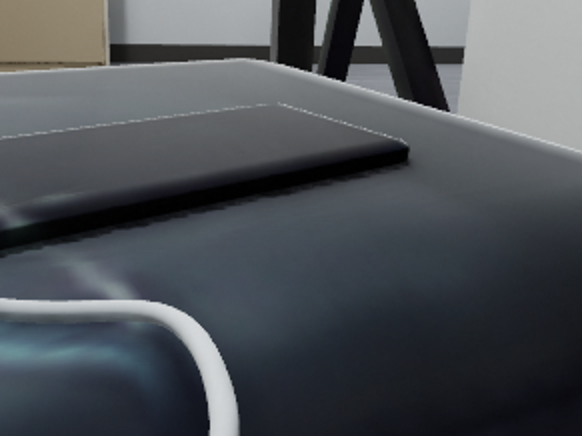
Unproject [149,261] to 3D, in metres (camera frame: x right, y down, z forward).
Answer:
(-0.034, 0.010, 0.167)

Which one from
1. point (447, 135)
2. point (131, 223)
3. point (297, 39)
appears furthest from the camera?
point (297, 39)

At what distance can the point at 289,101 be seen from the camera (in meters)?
0.348

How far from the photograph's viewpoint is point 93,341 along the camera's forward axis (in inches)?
5.50

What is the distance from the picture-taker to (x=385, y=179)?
0.774ft

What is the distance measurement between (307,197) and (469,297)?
0.061m

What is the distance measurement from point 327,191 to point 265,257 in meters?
0.053

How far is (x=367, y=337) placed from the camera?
0.517ft

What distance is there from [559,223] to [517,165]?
5.2cm

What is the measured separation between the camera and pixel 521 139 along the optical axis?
0.981 ft

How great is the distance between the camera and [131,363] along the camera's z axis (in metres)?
0.137

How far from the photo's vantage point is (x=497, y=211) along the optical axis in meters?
0.214

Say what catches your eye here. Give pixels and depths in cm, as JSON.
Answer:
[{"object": "black phone", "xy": [209, 151], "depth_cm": 22.8}]

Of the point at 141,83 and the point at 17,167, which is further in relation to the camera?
the point at 141,83

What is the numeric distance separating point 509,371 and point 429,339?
2.0cm

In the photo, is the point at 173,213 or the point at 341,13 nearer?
the point at 173,213

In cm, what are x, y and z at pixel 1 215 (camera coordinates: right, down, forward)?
(-7.0, -0.1, 16.8)

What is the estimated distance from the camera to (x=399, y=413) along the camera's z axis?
0.489 ft
